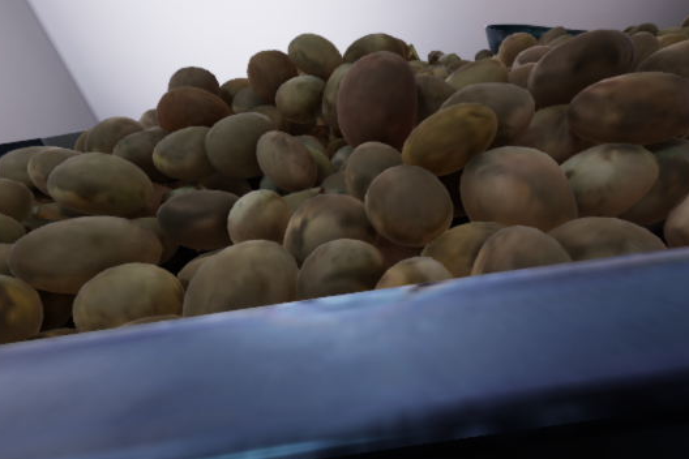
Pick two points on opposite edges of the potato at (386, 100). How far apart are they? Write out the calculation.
Actual size ~ 4.3 cm
Endpoints: (337, 97), (417, 102)
Size in pixels = sqrt((417 - 337)**2 + (102 - 97)**2) = 80 px
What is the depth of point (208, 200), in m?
0.142
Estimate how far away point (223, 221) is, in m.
0.143
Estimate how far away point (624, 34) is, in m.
0.145
